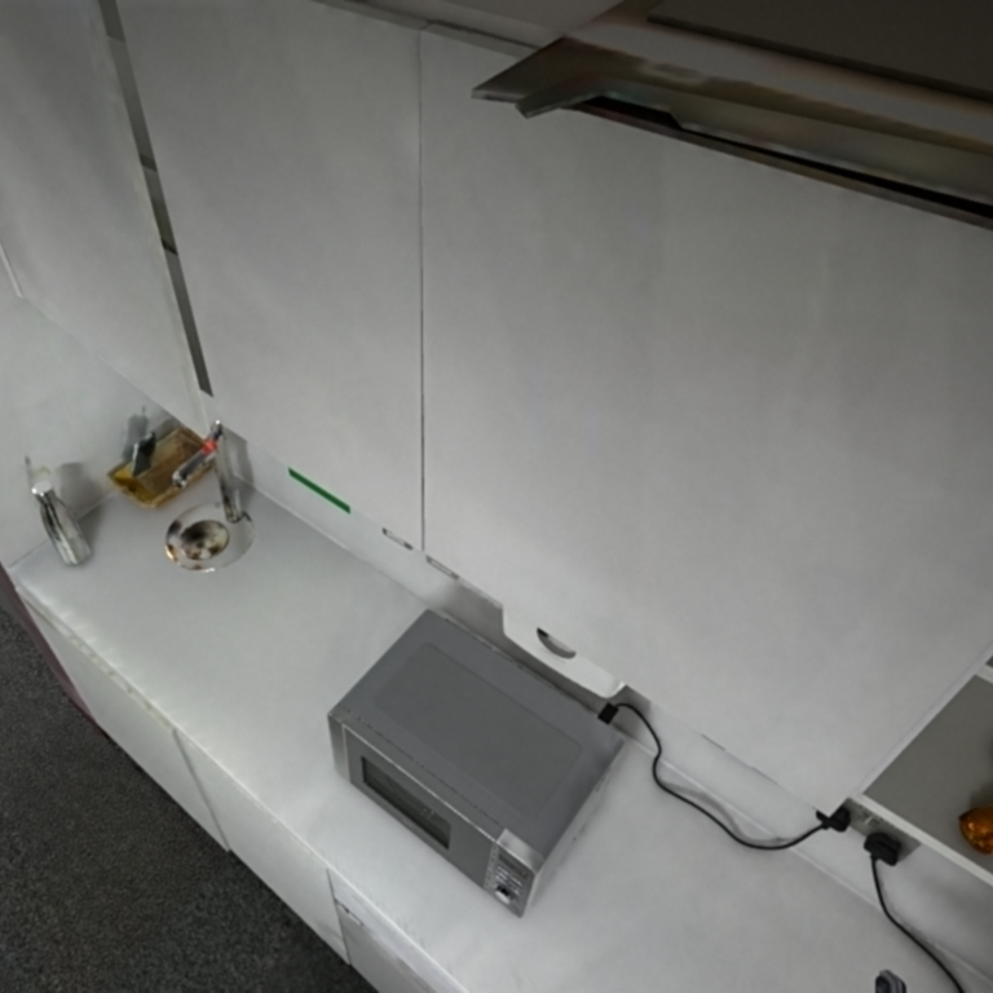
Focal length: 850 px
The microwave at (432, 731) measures 0.45 m across.
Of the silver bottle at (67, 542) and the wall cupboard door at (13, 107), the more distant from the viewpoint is the silver bottle.
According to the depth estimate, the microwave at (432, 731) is 1.48 m from the camera.
